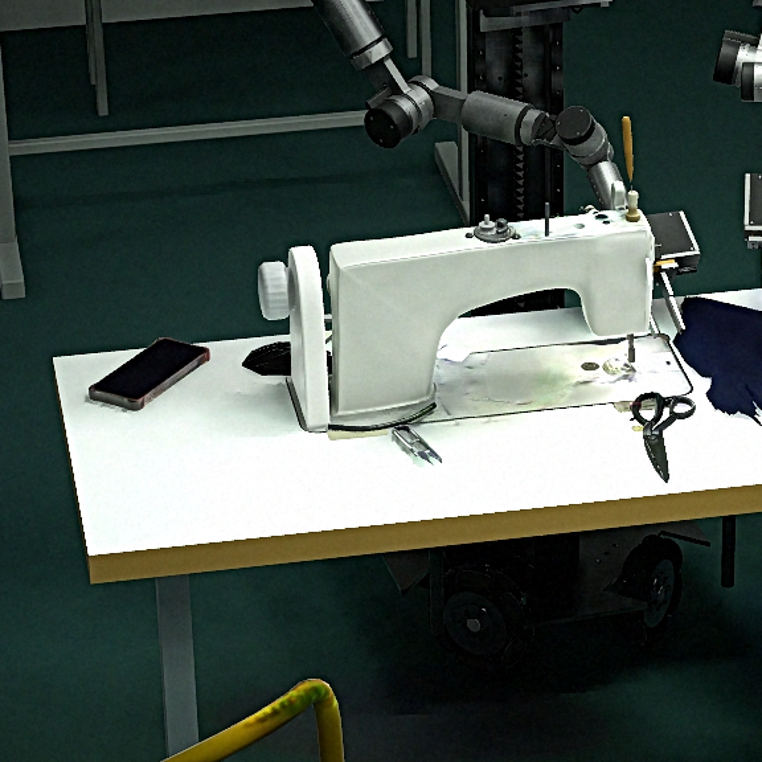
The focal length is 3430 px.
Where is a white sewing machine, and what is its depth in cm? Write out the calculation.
Location: (614, 252)
Opposite edges: (332, 333), (653, 261)
Size in the image = sqrt((653 - 332)^2 + (333 - 261)^2) = 329 px
True size ≈ 42.7 cm
Distance from the camera = focal length * true size / size in the image = 3430 * 42.7 / 329 = 445.2 cm
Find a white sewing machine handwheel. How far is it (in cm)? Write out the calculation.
Location: (279, 294)
Opposite edges: (273, 262), (279, 318)
Size in the image = sqrt((279 - 273)^2 + (318 - 262)^2) = 56 px
True size ≈ 7.3 cm
Distance from the camera = focal length * true size / size in the image = 3430 * 7.3 / 56 = 447.1 cm
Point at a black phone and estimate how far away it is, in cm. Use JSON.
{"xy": [143, 384], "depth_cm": 450.9}
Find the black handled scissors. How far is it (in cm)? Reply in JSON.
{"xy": [656, 439], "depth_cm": 436.3}
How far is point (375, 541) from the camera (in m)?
4.209
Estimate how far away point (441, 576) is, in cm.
509.9
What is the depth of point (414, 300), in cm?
441.4
